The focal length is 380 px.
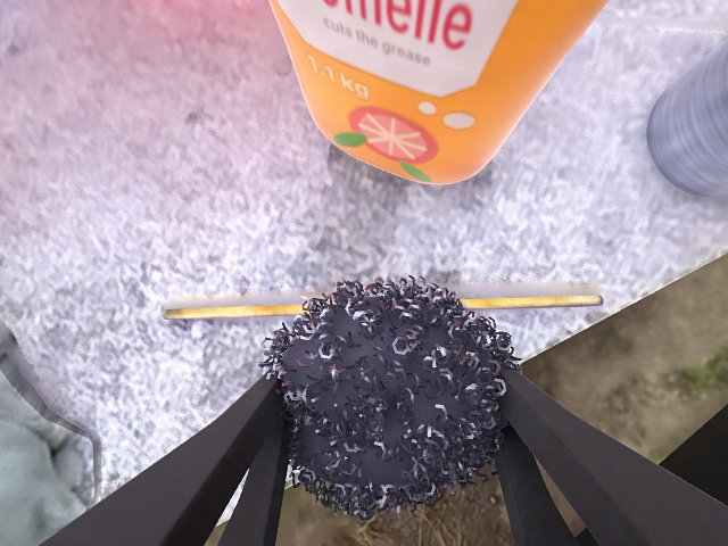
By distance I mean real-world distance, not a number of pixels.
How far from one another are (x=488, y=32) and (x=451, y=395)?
0.286 ft

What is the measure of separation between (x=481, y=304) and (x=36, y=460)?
0.815ft

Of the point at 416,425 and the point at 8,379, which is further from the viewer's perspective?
the point at 8,379

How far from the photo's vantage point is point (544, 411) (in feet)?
0.247

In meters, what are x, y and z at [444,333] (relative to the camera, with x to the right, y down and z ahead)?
(0.020, 0.015, 0.095)

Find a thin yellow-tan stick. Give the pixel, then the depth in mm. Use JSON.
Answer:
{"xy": [589, 299], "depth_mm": 199}

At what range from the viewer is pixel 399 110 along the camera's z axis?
141mm

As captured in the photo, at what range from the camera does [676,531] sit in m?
0.047

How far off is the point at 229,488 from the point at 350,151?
16.6cm

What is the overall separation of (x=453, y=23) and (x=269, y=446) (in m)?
0.114

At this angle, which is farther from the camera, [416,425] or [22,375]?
[22,375]

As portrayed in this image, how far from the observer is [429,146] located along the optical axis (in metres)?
0.158

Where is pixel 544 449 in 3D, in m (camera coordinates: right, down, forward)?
(0.034, 0.034, 0.072)

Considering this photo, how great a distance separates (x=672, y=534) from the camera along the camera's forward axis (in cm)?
4.7

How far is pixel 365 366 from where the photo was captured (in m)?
0.091

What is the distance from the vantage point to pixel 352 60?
12.3cm

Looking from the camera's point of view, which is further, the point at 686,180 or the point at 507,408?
the point at 686,180

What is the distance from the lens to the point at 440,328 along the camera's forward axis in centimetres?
9.6
